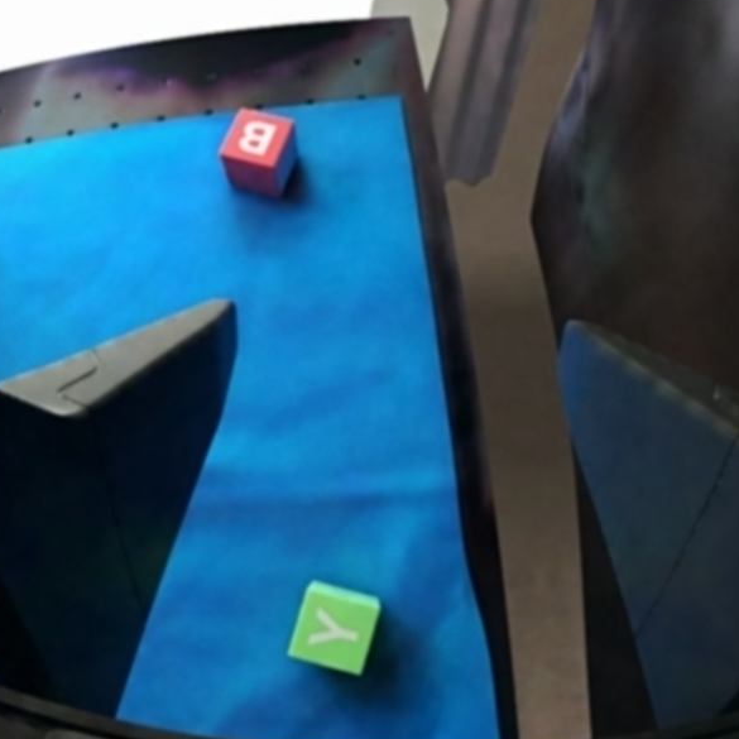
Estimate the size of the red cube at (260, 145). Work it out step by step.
Physical size: about 4.0 cm
Edge pixels: (249, 189), (268, 115)
Apparent size = sqrt((268 - 249)^2 + (189 - 115)^2) = 76 px
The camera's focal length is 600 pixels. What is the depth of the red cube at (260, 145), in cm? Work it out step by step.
Depth = focal length * physical size / apparent size = 600 * 4.0 / 76 = 31.6 cm
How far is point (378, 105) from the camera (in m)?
0.337
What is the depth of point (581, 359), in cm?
9.7
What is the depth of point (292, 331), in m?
0.286
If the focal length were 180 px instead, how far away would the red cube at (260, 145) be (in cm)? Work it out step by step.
Depth = focal length * physical size / apparent size = 180 * 4.0 / 76 = 9.5 cm
